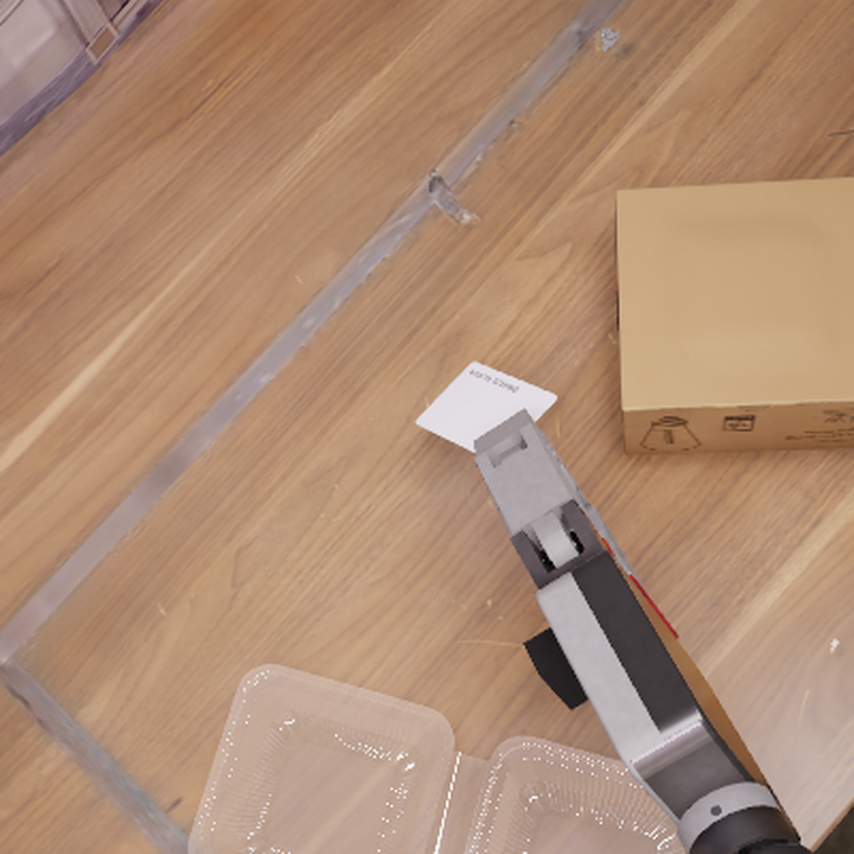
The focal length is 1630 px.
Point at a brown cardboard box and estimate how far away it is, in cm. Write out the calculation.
Location: (778, 353)
Edges: (746, 183), (759, 450)
Apparent span = √((759 − 746)² + (450 − 183)²) = 267 px
Real span ≈ 16.8 cm
Depth = focal length × real span / apparent span = 1630 × 16.8 / 267 = 102.6 cm
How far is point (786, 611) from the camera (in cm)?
101.0
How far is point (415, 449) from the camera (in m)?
1.093
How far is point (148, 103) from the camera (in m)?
1.231
